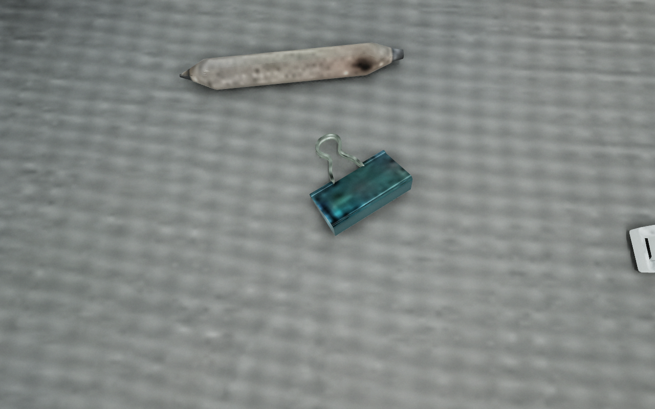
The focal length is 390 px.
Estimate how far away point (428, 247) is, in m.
0.144
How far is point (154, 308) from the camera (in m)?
0.140
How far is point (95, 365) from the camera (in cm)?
13.5
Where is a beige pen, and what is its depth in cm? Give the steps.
Location: (215, 77)
Opposite edges: (180, 77), (403, 55)
Size in the image = √((403 − 180)² + (77 − 55)²) = 224 px
Actual size ≈ 9.1 cm
Distance from the camera = focal length × actual size / size in the image = 390 × 9.1 / 224 = 15.8 cm
